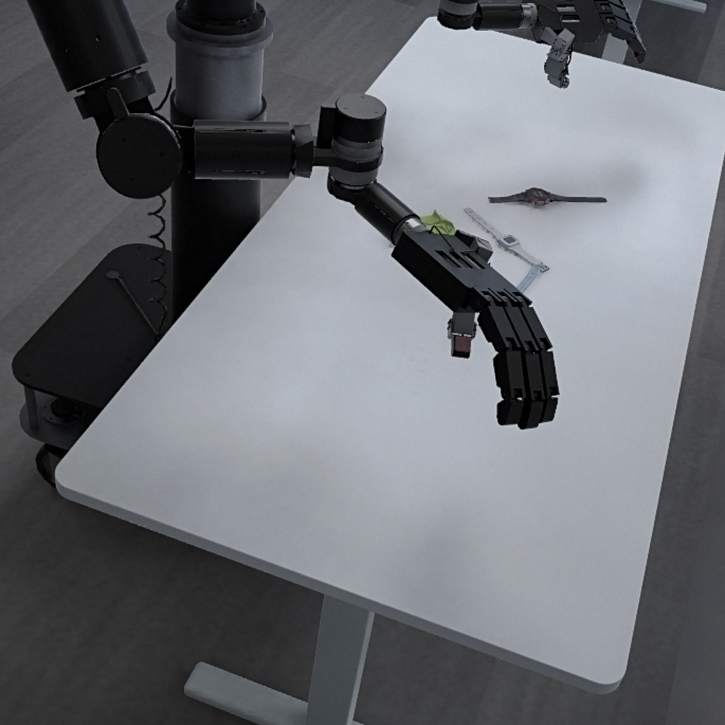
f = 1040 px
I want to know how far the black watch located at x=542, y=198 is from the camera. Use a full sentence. The distance from the camera to the black watch located at x=542, y=198 is 2.08 metres.
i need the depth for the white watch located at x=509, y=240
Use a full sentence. Relative to the camera, the white watch located at x=509, y=240 sits at a depth of 1.96 metres.
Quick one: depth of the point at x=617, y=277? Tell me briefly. The scene depth at the point at x=617, y=277 is 1.93 metres.
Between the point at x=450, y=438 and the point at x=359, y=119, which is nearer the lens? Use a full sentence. Between the point at x=359, y=119 and the point at x=450, y=438, the one more in the foreground is the point at x=359, y=119.
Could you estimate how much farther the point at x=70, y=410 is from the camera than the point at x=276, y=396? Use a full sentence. Behind the point at x=276, y=396, at a greater camera distance, sits the point at x=70, y=410, by 0.61 metres.
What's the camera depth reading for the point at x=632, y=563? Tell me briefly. The point at x=632, y=563 sits 1.42 metres from the camera.
